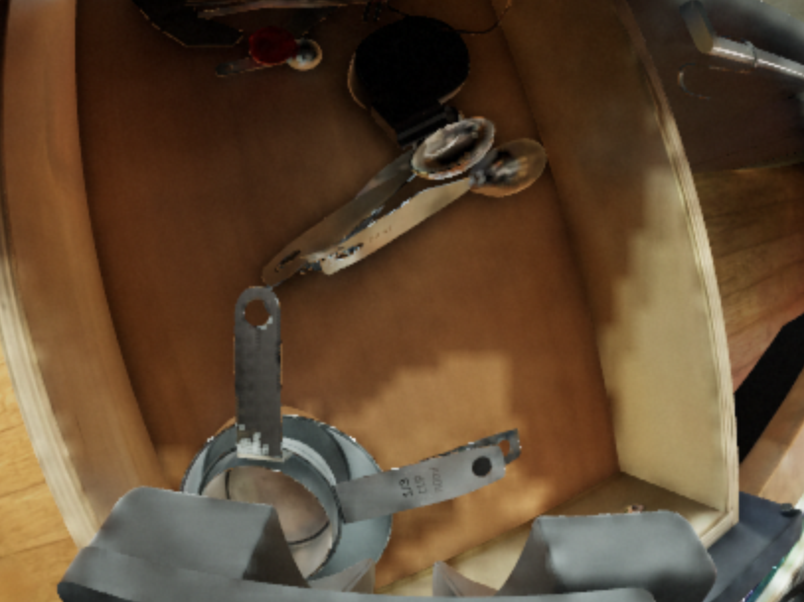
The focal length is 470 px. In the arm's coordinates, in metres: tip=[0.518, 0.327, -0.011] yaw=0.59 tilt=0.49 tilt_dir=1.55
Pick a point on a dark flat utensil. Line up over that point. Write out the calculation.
Dark flat utensil: pixel (176, 16)
Going straight down, the gripper lands at: (370, 513)
Offset right in the image ≈ -0.119 m
Offset up in the image ≈ 0.240 m
Image right, in the arm's axes = (cos(yaw), sin(yaw)) = (cos(0.59), sin(0.59)) = (0.831, 0.556)
Image up, in the arm's axes = (-sin(yaw), cos(yaw)) = (-0.556, 0.831)
Move = offset right × image right + offset up × image up = -0.119 × (0.831, 0.556) + 0.240 × (-0.556, 0.831) = (-0.232, 0.133) m
New position = tip + move = (0.518, 0.327) + (-0.232, 0.133) = (0.286, 0.460) m
Distance to move = √((-0.232)² + 0.133²) = 0.267 m
Lined up to begin with (within 0.02 m)? 0.267 ≥ 0.02, so no
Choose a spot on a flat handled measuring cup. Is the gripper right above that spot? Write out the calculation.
Flat handled measuring cup: pixel (273, 482)
Going straight down, the gripper lands at: (370, 513)
Offset right in the image ≈ -0.042 m
Offset up in the image ≈ 0.013 m
Image right, in the arm's axes = (cos(yaw), sin(yaw)) = (cos(0.59), sin(0.59)) = (0.831, 0.556)
Image up, in the arm's axes = (-sin(yaw), cos(yaw)) = (-0.556, 0.831)
Move = offset right × image right + offset up × image up = -0.042 × (0.831, 0.556) + 0.013 × (-0.556, 0.831) = (-0.042, -0.013) m
New position = tip + move = (0.518, 0.327) + (-0.042, -0.013) = (0.476, 0.314) m
Distance to move = √((-0.042)² + (-0.013)²) = 0.044 m
Lined up (within 0.02 m)? 0.044 ≥ 0.02, so no
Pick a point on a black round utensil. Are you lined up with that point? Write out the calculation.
Black round utensil: pixel (419, 58)
Going straight down, the gripper lands at: (370, 513)
Offset right in the image ≈ 0.012 m
Offset up in the image ≈ 0.222 m
Image right, in the arm's axes = (cos(yaw), sin(yaw)) = (cos(0.59), sin(0.59)) = (0.831, 0.556)
Image up, in the arm's axes = (-sin(yaw), cos(yaw)) = (-0.556, 0.831)
Move = offset right × image right + offset up × image up = 0.012 × (0.831, 0.556) + 0.222 × (-0.556, 0.831) = (-0.113, 0.191) m
New position = tip + move = (0.518, 0.327) + (-0.113, 0.191) = (0.405, 0.518) m
Distance to move = √((-0.113)² + 0.191²) = 0.222 m
Lined up (within 0.02 m)? 0.222 ≥ 0.02, so no
